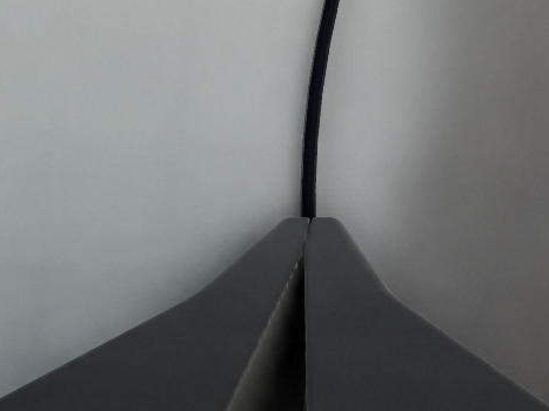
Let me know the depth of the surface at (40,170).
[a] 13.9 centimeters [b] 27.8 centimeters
a
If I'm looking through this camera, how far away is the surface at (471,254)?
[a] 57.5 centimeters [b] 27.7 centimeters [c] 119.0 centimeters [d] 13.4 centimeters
d
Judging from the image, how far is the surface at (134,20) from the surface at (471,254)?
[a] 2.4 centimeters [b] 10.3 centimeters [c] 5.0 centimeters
c
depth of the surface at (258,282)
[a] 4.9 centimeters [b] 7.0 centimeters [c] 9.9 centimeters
c
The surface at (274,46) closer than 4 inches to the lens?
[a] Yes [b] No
b
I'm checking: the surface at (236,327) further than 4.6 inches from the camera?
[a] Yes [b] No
b
